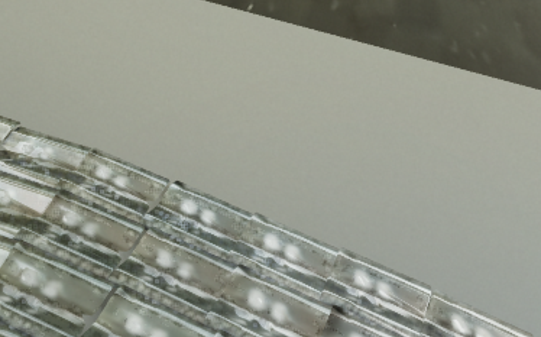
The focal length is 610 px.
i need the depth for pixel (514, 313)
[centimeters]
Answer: Somewhere near 11.5 centimetres.
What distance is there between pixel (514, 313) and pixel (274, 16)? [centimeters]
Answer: Close to 20.2 centimetres.
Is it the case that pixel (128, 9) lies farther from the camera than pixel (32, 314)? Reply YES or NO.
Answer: YES
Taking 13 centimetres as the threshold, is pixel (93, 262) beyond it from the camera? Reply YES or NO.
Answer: NO
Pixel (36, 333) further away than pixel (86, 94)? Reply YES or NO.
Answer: NO
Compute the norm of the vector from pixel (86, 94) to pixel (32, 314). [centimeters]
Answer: They're about 6.8 centimetres apart.
